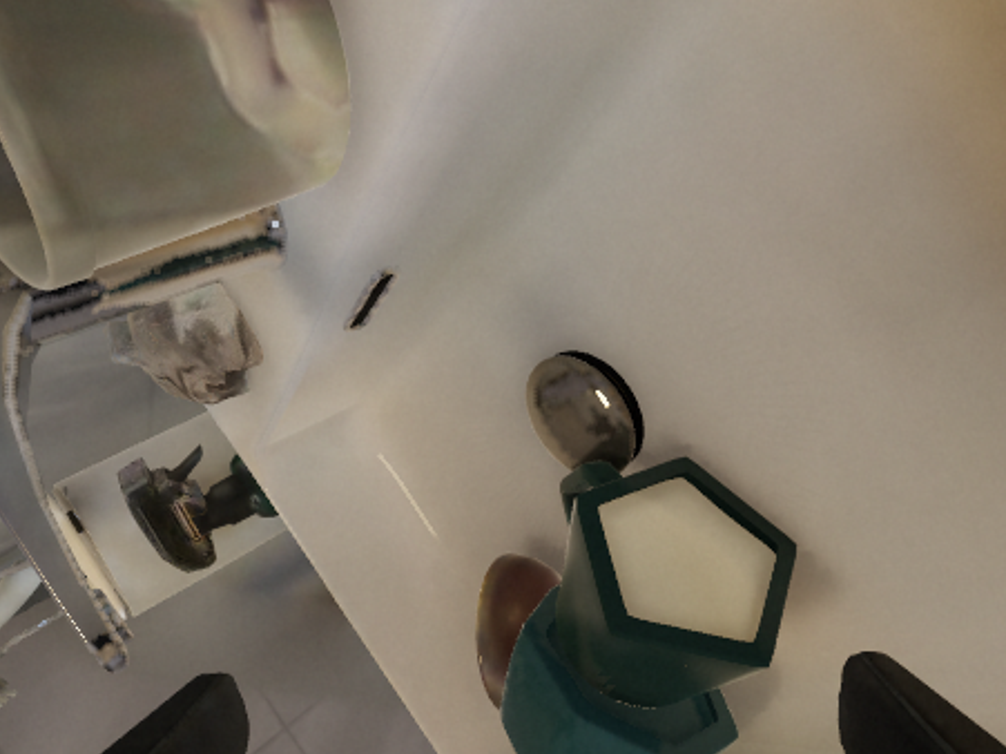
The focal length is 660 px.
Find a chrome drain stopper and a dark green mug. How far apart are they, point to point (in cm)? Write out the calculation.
Chrome drain stopper: at (560, 413), depth ~ 31.8 cm
Dark green mug: at (672, 569), depth ~ 25.9 cm
Gap across the image ~ 7.6 cm
Depth gap = 31.8 - 25.9 = 5.9 cm
Straight-line distance = sqrt(gap across the image**2 + depth gap**2) = sqrt(7.6**2 + 5.9**2) = 9.6 cm
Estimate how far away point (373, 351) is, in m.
0.366
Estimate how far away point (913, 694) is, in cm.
8.6
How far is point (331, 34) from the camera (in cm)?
18.0
